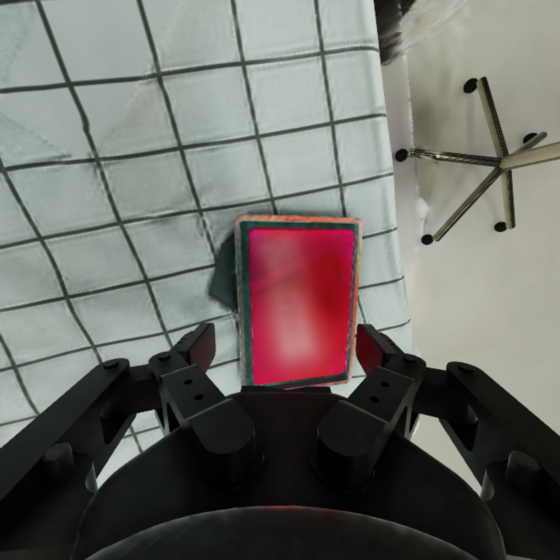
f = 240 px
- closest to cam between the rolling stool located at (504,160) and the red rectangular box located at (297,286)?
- The red rectangular box.
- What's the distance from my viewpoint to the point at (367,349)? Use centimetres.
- 12.5 cm.
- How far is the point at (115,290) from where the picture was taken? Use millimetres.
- 156 mm.
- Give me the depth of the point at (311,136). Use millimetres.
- 152 mm.
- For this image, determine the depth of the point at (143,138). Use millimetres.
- 140 mm.
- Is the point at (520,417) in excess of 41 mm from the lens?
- Yes.
